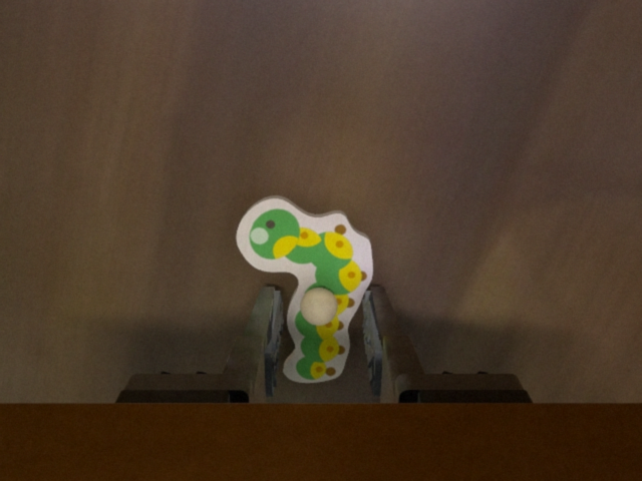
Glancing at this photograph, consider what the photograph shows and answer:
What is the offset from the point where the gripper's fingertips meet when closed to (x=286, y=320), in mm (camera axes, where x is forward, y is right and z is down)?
(13, -13, 5)

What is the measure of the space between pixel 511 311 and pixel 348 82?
9.9cm

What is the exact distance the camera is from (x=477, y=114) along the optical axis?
0.608ft

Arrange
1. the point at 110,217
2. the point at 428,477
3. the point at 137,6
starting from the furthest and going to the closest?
1. the point at 110,217
2. the point at 137,6
3. the point at 428,477

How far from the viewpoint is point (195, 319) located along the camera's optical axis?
0.21 meters

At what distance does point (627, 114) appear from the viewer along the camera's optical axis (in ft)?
0.61

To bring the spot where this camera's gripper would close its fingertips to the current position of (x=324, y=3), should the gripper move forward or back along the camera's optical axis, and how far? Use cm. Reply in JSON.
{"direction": "back", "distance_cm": 2.6}

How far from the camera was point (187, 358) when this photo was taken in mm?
218

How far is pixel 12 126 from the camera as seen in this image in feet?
0.61

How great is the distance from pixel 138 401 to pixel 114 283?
0.09m

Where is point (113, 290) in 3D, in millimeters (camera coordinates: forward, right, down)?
(208, -73, 18)

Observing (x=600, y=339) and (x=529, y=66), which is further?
(x=600, y=339)

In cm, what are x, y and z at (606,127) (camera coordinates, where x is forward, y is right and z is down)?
(18.7, 9.0, -3.6)

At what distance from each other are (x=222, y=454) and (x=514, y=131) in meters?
0.14

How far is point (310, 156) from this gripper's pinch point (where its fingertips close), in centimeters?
5.1

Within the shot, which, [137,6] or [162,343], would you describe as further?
[162,343]

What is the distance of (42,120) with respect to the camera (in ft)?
0.61

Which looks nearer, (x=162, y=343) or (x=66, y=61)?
(x=66, y=61)

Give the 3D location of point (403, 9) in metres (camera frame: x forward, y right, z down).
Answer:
(0.174, 0.024, -0.068)

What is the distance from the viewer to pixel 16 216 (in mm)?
198

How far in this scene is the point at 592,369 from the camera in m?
0.22

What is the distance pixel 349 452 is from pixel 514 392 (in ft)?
0.14

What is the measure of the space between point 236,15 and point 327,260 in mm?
82

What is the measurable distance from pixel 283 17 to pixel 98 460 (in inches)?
5.12

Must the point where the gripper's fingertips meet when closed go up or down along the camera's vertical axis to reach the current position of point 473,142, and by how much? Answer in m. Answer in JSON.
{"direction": "up", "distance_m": 0.055}

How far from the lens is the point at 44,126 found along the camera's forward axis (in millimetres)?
187

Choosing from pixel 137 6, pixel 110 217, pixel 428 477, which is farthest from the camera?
pixel 110 217
